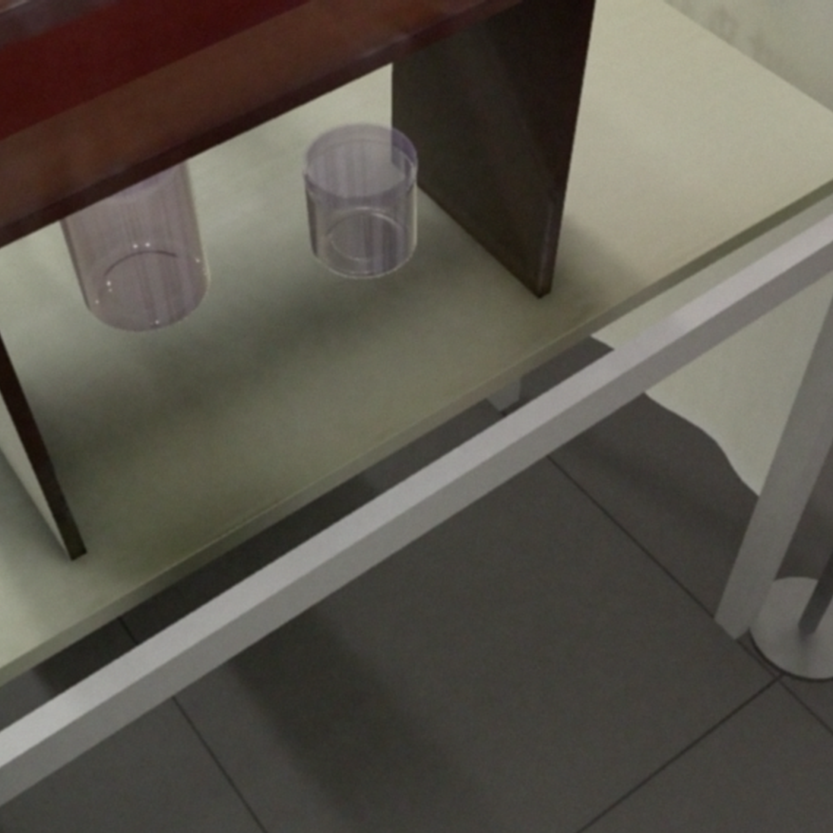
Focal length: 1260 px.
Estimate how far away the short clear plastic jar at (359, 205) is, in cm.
90.1
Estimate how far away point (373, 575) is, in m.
1.637
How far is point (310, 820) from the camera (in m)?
1.443
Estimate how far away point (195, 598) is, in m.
1.630
